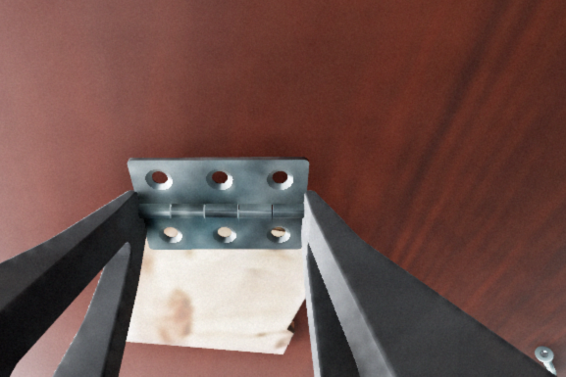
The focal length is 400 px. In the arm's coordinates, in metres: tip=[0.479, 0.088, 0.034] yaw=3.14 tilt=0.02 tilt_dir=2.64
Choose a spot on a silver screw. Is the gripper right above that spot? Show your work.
Silver screw: at (541, 352)
Going straight down, the gripper lands at: (227, 166)
Gap right in the picture ~ 0.150 m
Gap up in the picture ~ -0.113 m
Picture right, in the arm's axes = (cos(yaw), sin(yaw)) = (cos(3.14), sin(3.14)) = (-1.000, 0.002)
Picture up, in the arm's axes = (-sin(yaw), cos(yaw)) = (-0.002, -1.000)
Move = gap right * picture right + gap up * picture up = 0.150 * (-1.000, 0.002) + (-0.113) * (-0.002, -1.000) = (-0.150, 0.113) m
New position = tip + move = (0.479, 0.088) + (-0.150, 0.113) = (0.329, 0.201) m
Distance to move = sqrt((-0.150)**2 + 0.113**2) = 0.188 m
Lined up (within 0.02 m)? 0.188 >= 0.02, so no
